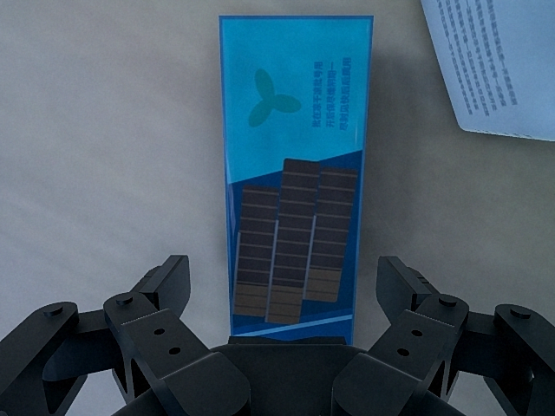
Prompt: Can you see whether the spot at (133, 185) or the blue cookie box located at (271, 191) is farther from the camera?
Response: the spot at (133, 185)

Prompt: Can you see whether the spot at (362, 238) or the spot at (549, 405) is farther from the camera?
Response: the spot at (362, 238)

Prompt: Can you see whether the spot at (437, 407) or the spot at (532, 313) is farther from the camera?
Response: the spot at (532, 313)

Prompt: Distance from camera to the spot at (317, 29): does it exceed 5 cm?
Response: yes

Prompt: In the actual world, the blue cookie box located at (271, 191) is how far from the spot at (133, 185)?
Response: approximately 8 cm

Prompt: Based on this photo, what's the distance between the spot at (43, 375) and the spot at (532, 313)?
Response: approximately 14 cm

Prompt: Need depth of the spot at (43, 375) from the camera.
Response: approximately 9 cm

